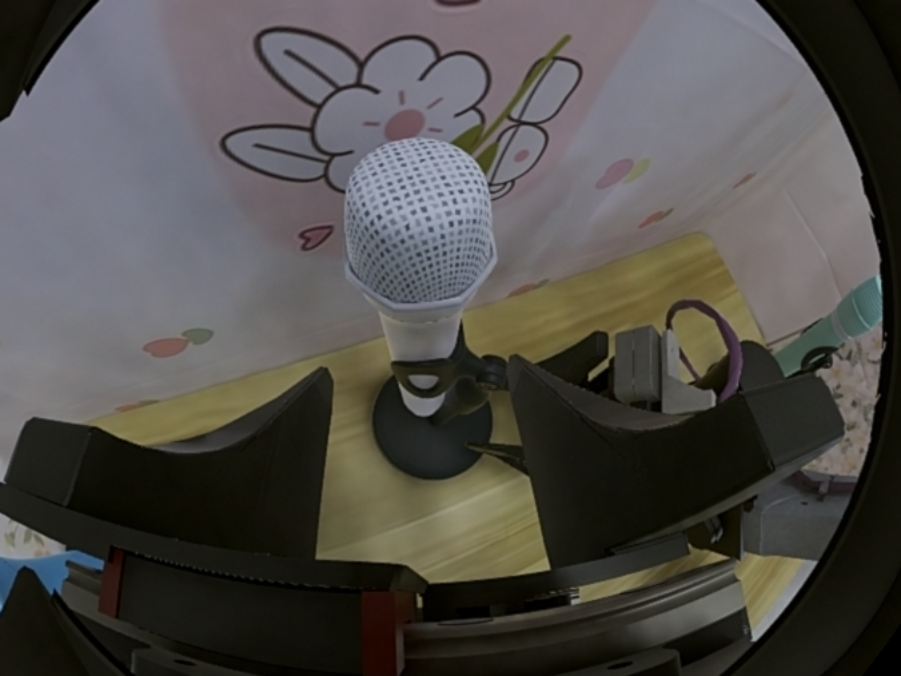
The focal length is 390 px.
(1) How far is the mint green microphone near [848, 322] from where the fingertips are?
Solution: 41.2 cm
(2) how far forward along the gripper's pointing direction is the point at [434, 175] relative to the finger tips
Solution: 0.7 cm
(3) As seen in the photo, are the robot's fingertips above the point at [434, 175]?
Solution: No
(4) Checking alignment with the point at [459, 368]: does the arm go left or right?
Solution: Right
